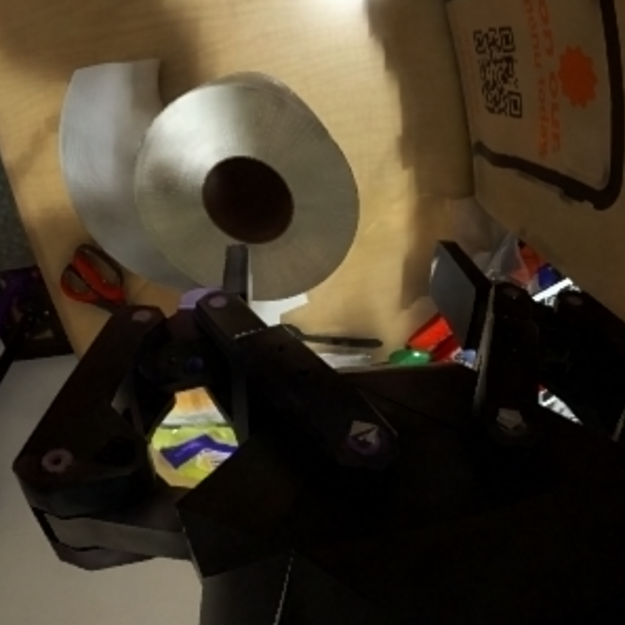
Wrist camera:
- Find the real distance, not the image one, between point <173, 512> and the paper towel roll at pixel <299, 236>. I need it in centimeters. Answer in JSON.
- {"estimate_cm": 17.8}
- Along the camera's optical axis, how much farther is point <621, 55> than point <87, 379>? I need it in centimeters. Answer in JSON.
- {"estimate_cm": 12.9}
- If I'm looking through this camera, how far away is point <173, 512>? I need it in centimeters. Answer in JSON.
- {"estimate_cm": 7.3}
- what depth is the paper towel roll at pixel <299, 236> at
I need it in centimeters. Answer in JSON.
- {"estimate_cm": 23.6}
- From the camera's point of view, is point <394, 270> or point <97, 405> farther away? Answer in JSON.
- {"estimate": "point <394, 270>"}
